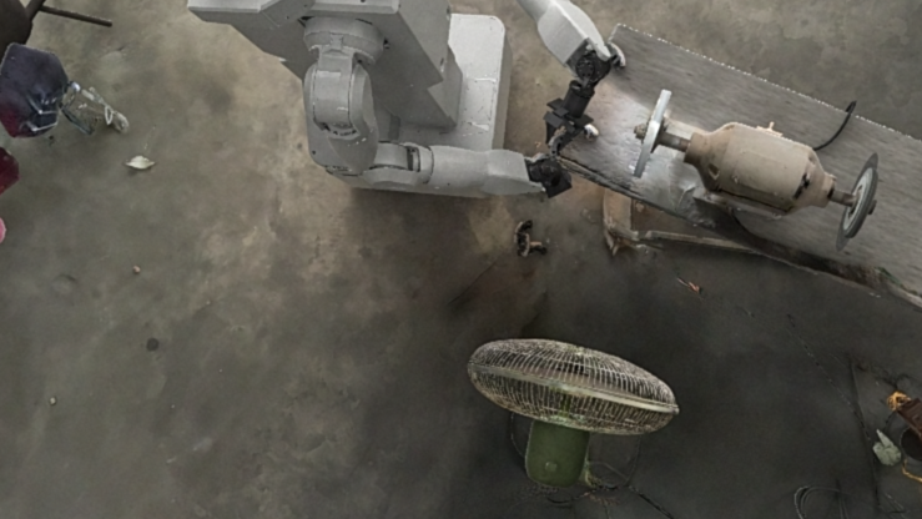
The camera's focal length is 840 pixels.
Straight-line distance, the beige grinder motor near 767,177 to the reddish-brown power socket near 918,434: 3 feet.
The overall length of the beige grinder motor near 767,177 works out to 1 foot.
The grey grinding wheel near 868,182 sits 6 feet from the camera.
Of the reddish-brown power socket near 918,434 and the beige grinder motor near 767,177, the more remote from the camera is the reddish-brown power socket.
